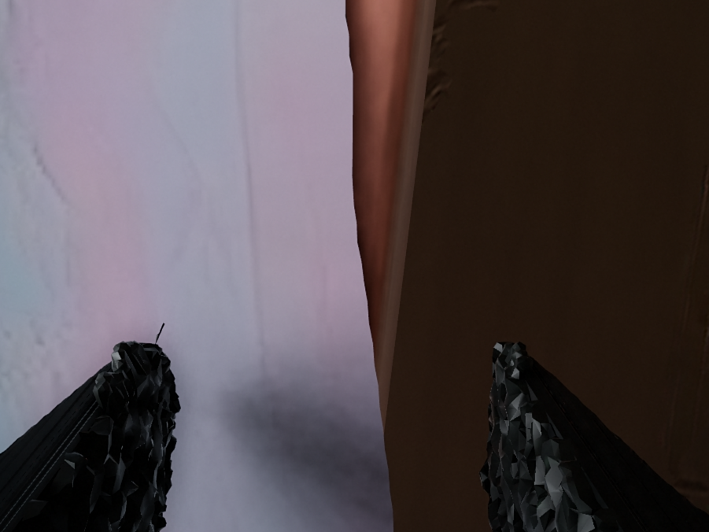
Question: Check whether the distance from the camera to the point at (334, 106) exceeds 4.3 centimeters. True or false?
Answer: true

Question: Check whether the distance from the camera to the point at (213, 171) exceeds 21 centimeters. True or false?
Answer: false

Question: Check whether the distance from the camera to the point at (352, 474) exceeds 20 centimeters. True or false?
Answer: false

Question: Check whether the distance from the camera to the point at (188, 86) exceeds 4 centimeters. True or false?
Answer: true

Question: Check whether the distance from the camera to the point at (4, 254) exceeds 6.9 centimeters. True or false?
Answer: true

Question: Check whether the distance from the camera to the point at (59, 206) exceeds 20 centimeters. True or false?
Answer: false

